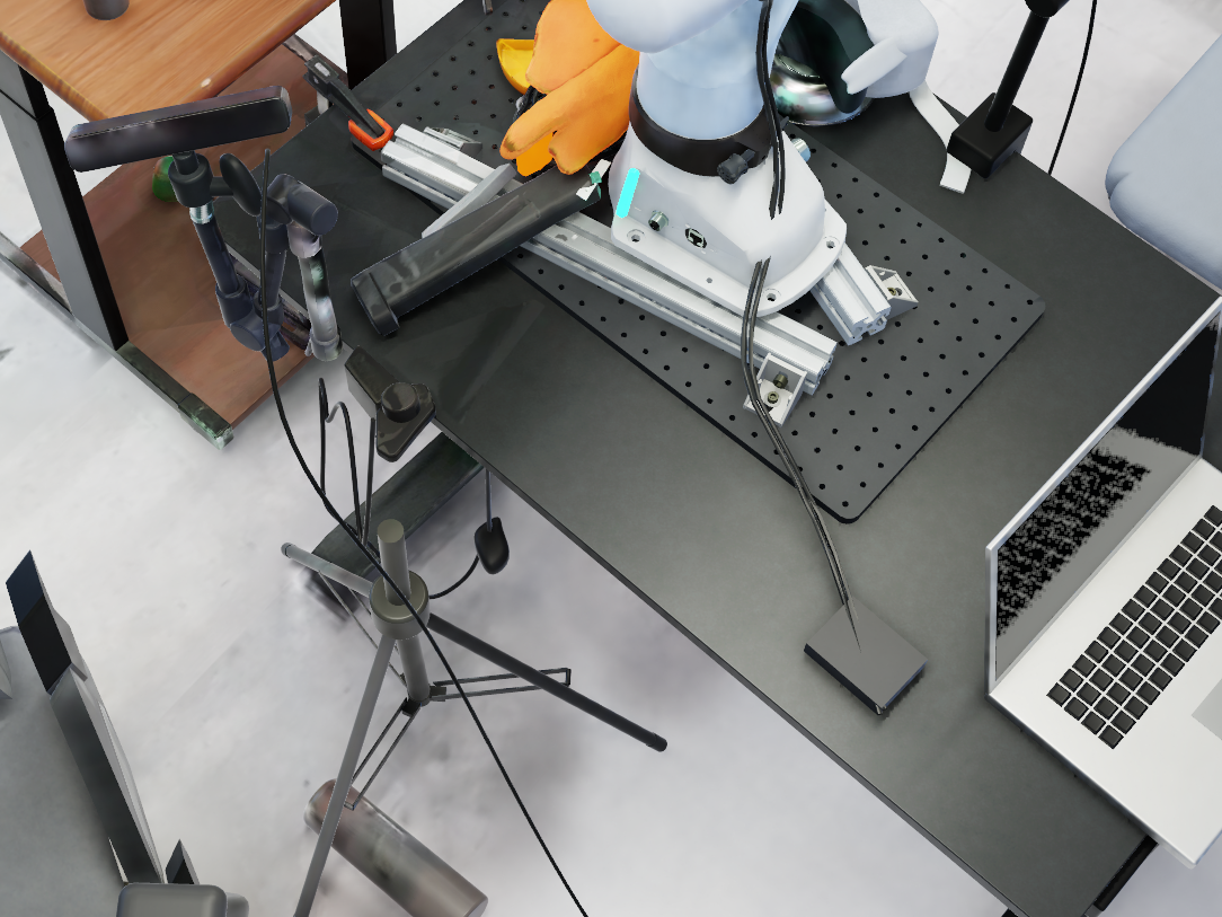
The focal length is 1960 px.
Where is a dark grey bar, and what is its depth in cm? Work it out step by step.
Location: (496, 226)
Endpoints: (462, 197), (500, 257)
Size in the image = sqrt((500 - 462)^2 + (257 - 197)^2) = 71 px
True size ≈ 6.7 cm
Distance from the camera = focal length * true size / size in the image = 1960 * 6.7 / 71 = 185.0 cm
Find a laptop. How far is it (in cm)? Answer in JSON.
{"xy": [1156, 644], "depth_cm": 164.2}
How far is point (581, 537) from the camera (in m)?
1.691
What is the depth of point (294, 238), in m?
1.597
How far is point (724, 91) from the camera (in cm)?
159.3
